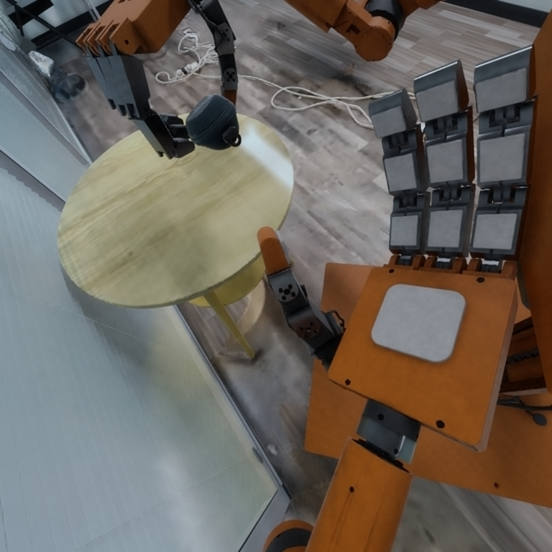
- What's the z-distance of the black glasses case at (x=219, y=128) from the camera? Use millimeters.
- Roughly 341 millimetres.
- Taking 160 millimetres as the threshold, is pixel (x=502, y=261) beyond it from the camera?
- Yes.
- How far from the camera would you say pixel (x=512, y=273) is? Use millimeters.
- Pixel (x=512, y=273) sits about 227 millimetres away.
- Please determine how far apart pixel (x=461, y=339) and the black glasses case at (x=219, y=128) are. Use millimeters.
- 339 millimetres
